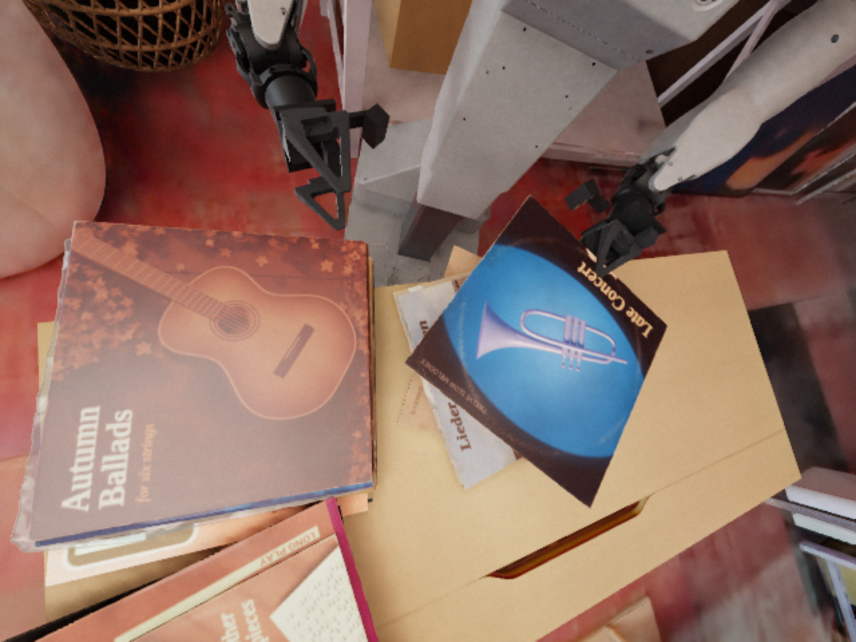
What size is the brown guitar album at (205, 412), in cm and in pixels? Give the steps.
Physical size ≈ 31.7 cm
Endpoints: (199, 512), (218, 230)
Size in pixels = sqrt((218 - 199)^2 + (512 - 230)^2) = 283 px
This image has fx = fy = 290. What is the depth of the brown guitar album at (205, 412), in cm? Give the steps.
Depth = focal length * physical size / size in pixels = 290 * 31.7 / 283 = 32.5 cm
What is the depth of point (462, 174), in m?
0.577
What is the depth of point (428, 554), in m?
0.412
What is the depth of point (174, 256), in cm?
33.4
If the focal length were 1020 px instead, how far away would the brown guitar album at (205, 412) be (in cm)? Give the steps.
Depth = focal length * physical size / size in pixels = 1020 * 31.7 / 283 = 114.3 cm
